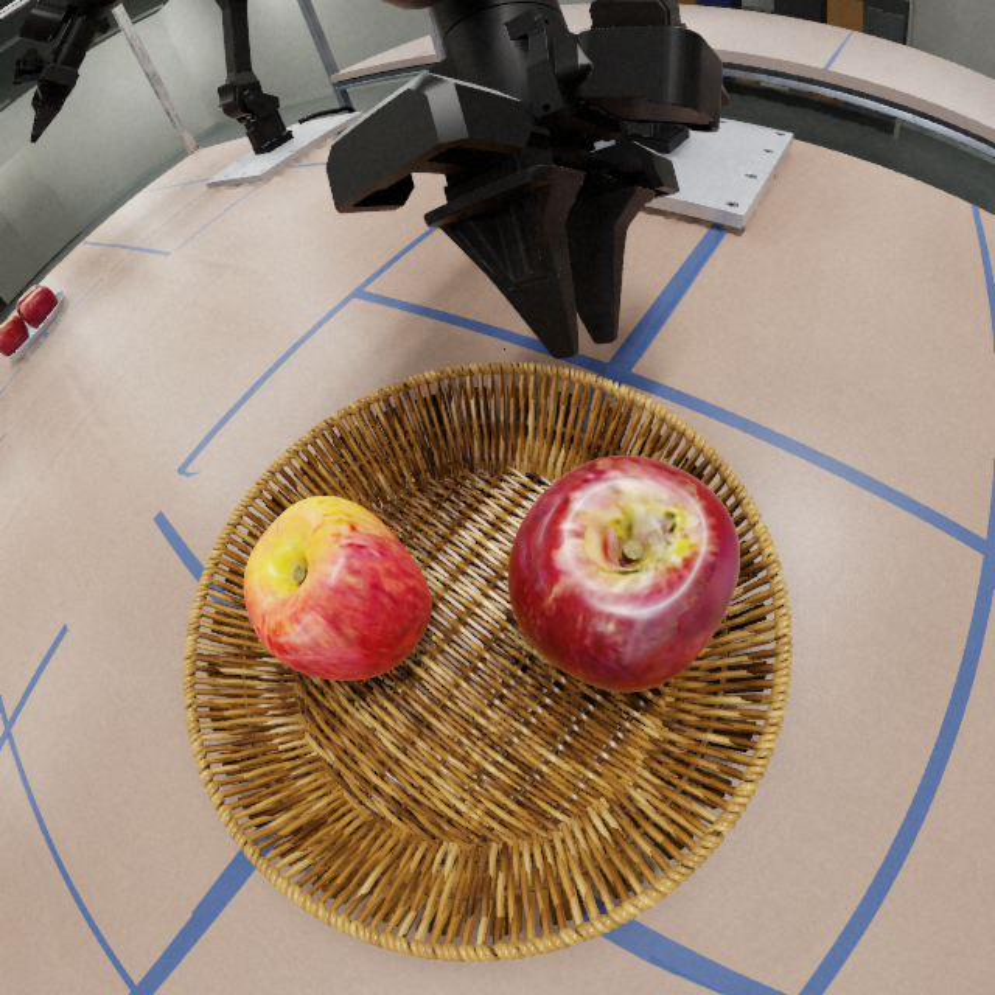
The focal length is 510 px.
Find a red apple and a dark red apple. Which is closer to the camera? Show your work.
Red apple: pixel (38, 300), depth ~ 62.3 cm
Dark red apple: pixel (663, 554), depth ~ 14.2 cm
Comparison: 14.2 < 62.3
Answer: dark red apple
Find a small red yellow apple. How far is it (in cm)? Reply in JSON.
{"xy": [328, 548], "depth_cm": 16.5}
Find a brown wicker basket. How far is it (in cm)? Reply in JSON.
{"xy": [488, 743], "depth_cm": 19.1}
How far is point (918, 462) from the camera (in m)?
0.21
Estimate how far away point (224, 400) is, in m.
0.36
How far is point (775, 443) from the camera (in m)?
0.24
